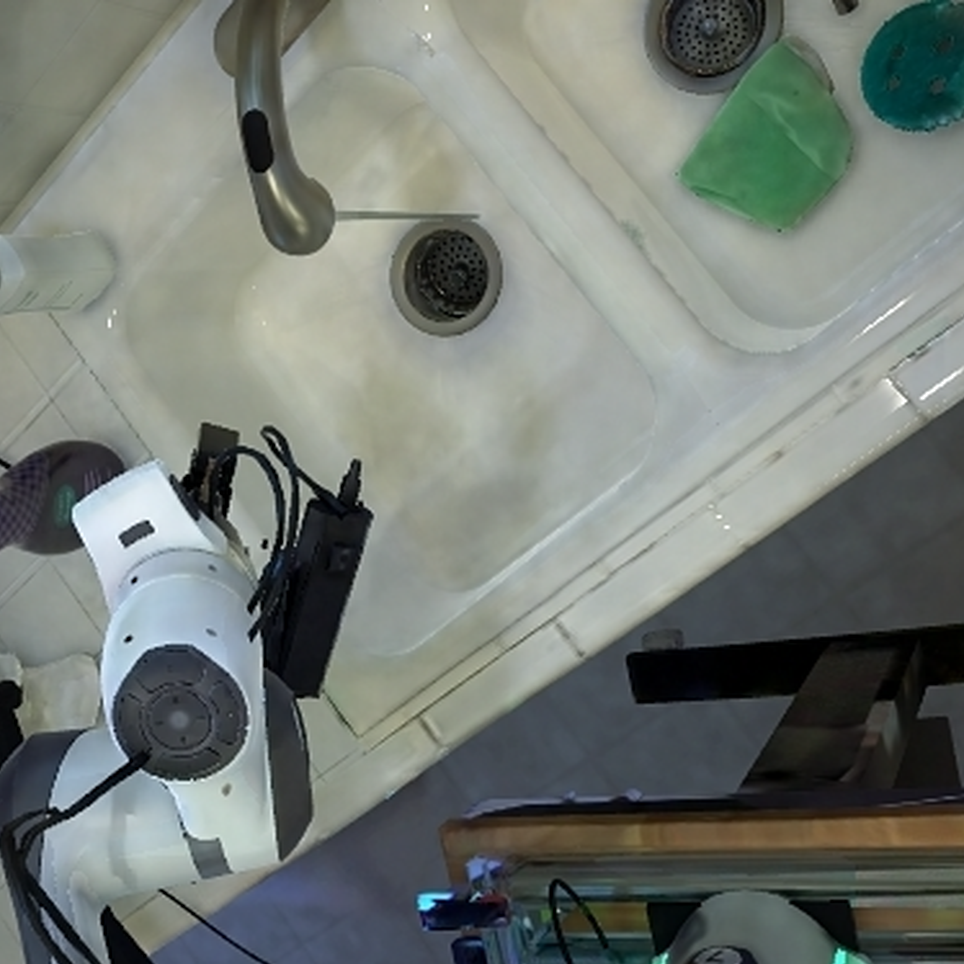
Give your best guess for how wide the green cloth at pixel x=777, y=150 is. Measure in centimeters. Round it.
11

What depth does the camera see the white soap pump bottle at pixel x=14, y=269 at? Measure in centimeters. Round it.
115

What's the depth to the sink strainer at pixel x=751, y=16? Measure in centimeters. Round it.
117

